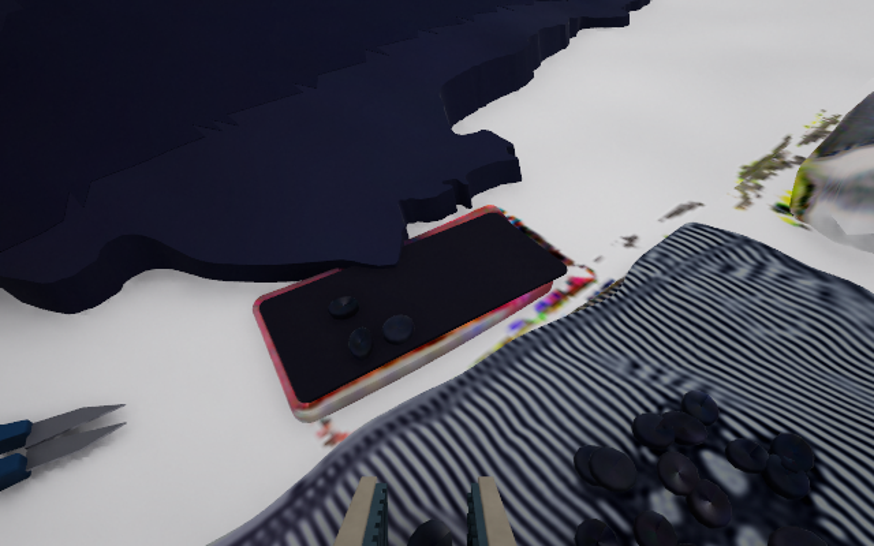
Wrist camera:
Which of the spot at column 637, row 519 and the navy jacket at column 287, row 221 is closer to the fingertips? Tell me briefly.
Looks like the spot at column 637, row 519.
which direction should the robot hand go, and how much, to face the phone at column 459, row 275 straight on
Report lengths in cm. Answer in a sentence.
Translate 1.5 cm to the right and 4.9 cm up.
Right or left: which way to slide the gripper toward the small thread snips at column 49, row 426? Answer in a sentence.
It's left for the small thread snips at column 49, row 426.
how to center the jaws on the spot at column 559, row 332? left or right, up or down, how much
Report lengths in cm. Tell me briefly.
Roughly 6.1 cm to the right and 2.5 cm up.
Determine how far the end effector tips are from the black button at column 709, row 412. Report lengths in cm. Tell me briefly.
Approximately 11.7 cm.
